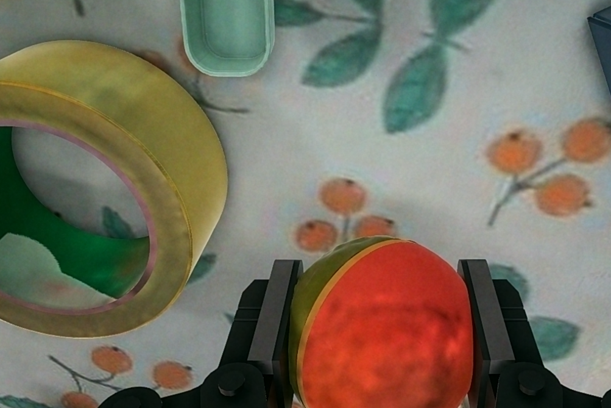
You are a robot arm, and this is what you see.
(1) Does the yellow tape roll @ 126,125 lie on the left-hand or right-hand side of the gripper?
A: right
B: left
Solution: B
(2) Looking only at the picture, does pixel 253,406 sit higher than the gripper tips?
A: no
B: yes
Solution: A
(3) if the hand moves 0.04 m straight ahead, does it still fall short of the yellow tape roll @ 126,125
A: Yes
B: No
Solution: A
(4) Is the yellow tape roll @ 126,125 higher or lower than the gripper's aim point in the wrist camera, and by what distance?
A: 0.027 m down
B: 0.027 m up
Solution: B
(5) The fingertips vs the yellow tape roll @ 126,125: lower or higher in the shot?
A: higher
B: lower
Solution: B
